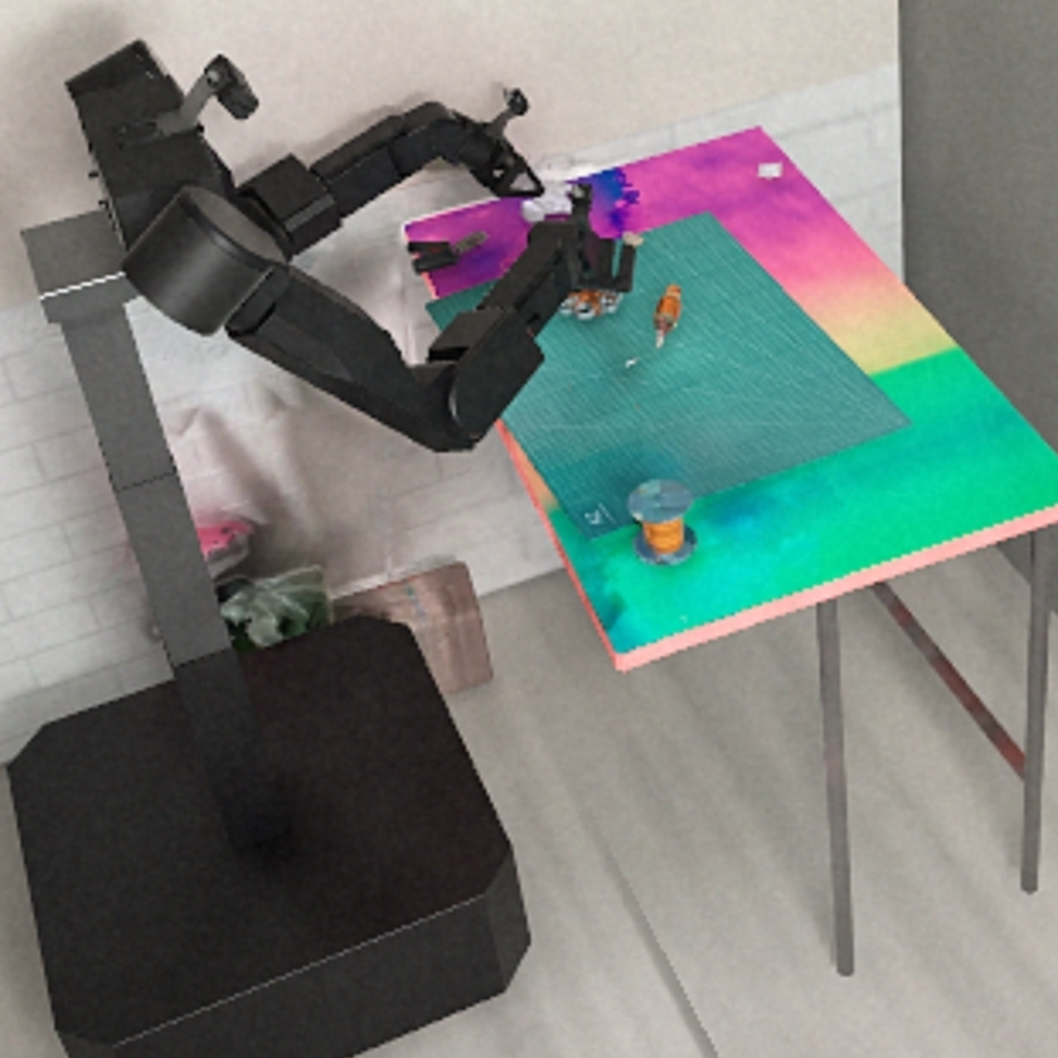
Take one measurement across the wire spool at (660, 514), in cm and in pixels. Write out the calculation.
Physical size ≈ 9.8 cm
Edge pixels: (657, 479), (665, 564)
Size in pixels = √((665 − 657)² + (564 − 479)²) = 85 px
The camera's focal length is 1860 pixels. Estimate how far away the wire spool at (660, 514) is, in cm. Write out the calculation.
Depth = focal length × physical size ÷ size in pixels = 1860 × 9.8 ÷ 85 = 214.4 cm
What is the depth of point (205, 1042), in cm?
236.3
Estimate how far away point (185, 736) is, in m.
2.711
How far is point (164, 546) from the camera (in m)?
2.233
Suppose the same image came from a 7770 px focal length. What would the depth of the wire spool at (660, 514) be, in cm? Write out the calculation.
Depth = focal length × physical size ÷ size in pixels = 7770 × 9.8 ÷ 85 = 895.8 cm
